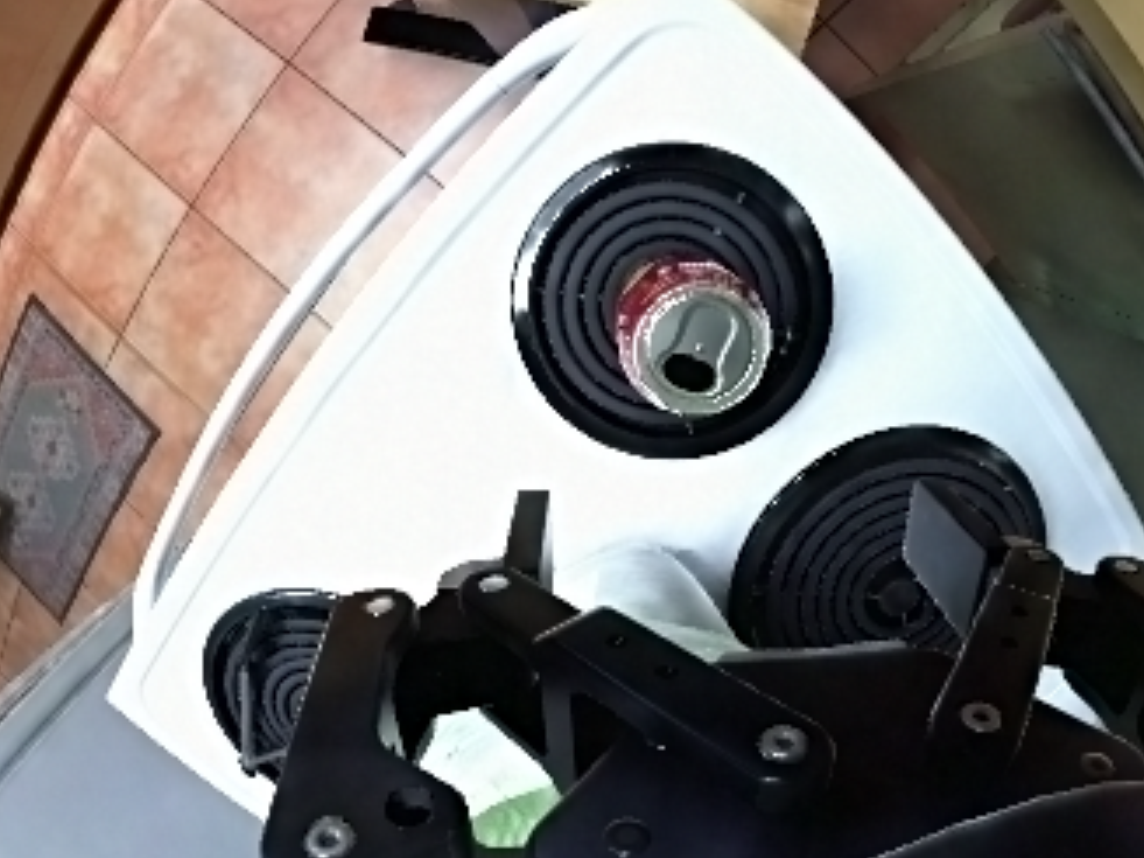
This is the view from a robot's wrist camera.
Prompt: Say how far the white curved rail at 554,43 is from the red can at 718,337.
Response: 0.262 metres.

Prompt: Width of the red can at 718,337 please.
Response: 0.064 metres.

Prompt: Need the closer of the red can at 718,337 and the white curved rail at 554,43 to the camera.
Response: The red can.

